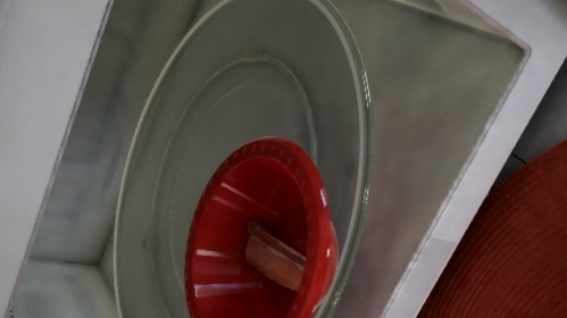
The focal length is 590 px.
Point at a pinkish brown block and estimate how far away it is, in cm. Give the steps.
Position in the image: (268, 247)
Edges: (262, 271), (282, 243)
Span in pixels = √((282 − 262)² + (271 − 243)²) = 34 px
Actual span ≈ 2.4 cm
Depth = focal length × actual span ÷ span in pixels = 590 × 2.4 ÷ 34 = 41.6 cm
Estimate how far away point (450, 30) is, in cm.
36.4
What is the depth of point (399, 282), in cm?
36.2
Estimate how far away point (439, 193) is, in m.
0.352
